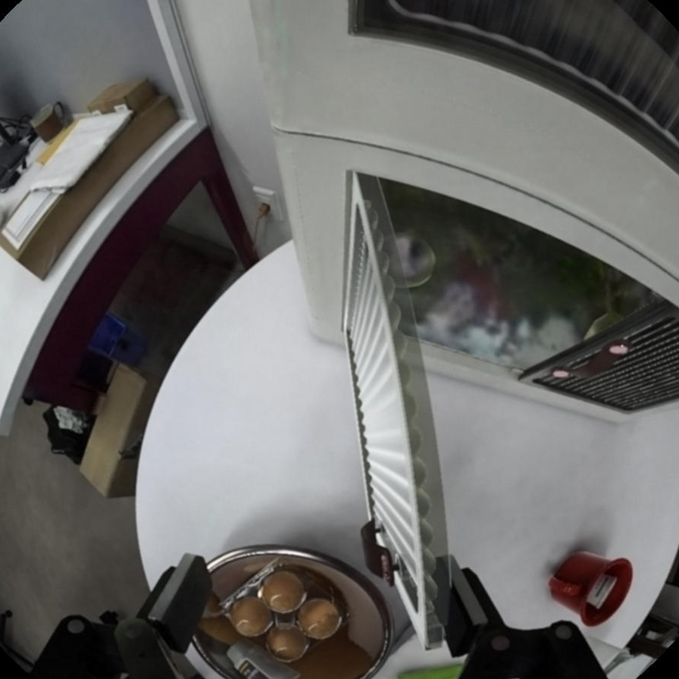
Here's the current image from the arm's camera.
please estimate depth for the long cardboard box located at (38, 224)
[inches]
13.2 in
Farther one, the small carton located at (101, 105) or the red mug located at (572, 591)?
The small carton
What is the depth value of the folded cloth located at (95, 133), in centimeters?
38.3 cm
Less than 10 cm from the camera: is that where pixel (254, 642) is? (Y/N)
N
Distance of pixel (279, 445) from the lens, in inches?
12.8 in
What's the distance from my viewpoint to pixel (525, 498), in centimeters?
30.1 cm
